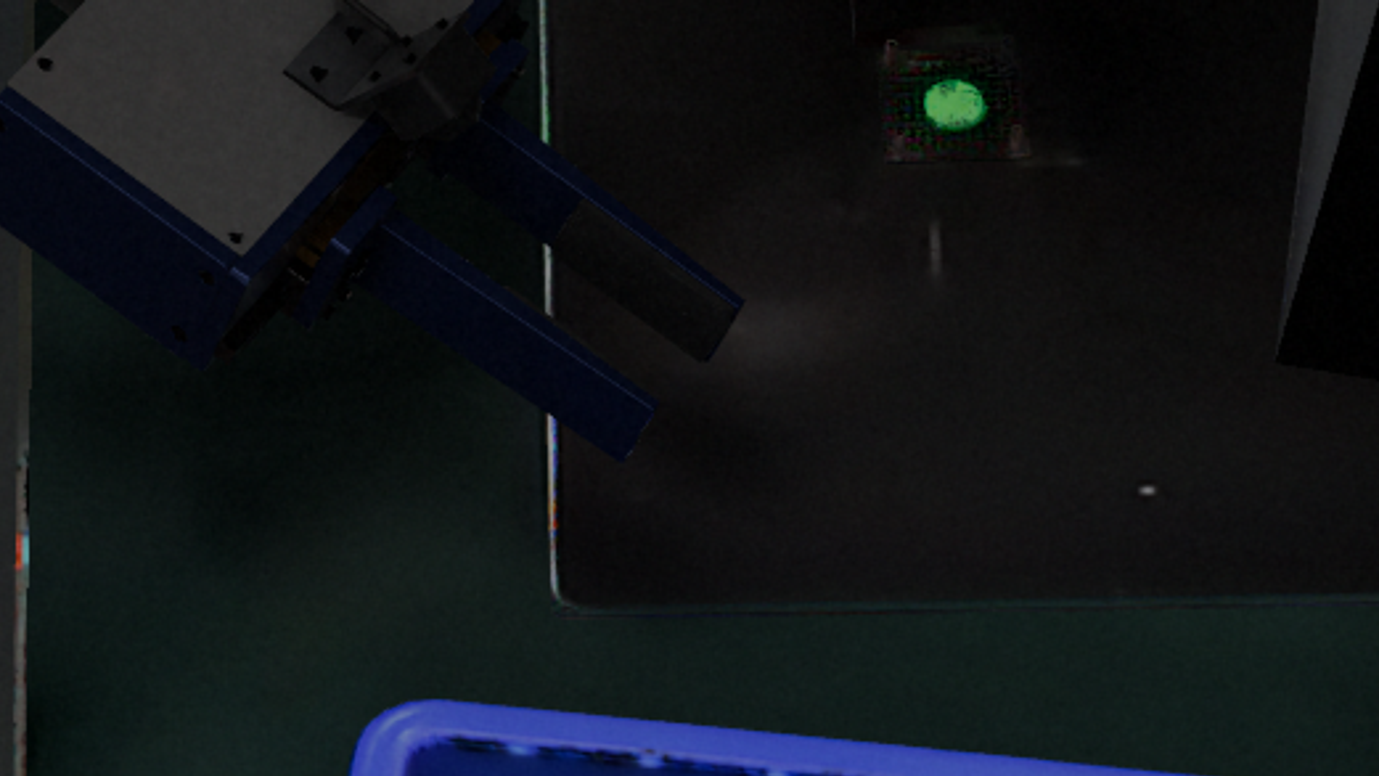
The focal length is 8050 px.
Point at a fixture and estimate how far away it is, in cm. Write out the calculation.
Pixel: (964, 94)
Opposite edges: (879, 82), (1024, 77)
Size in pixels = sqrt((1024 - 879)**2 + (82 - 77)**2) = 145 px
Physical size ~ 4.2 cm
Depth = focal length * physical size / size in pixels = 8050 * 4.2 / 145 = 233.2 cm
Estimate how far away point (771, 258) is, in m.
2.297
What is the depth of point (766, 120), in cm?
232.8
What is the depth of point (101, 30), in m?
2.117
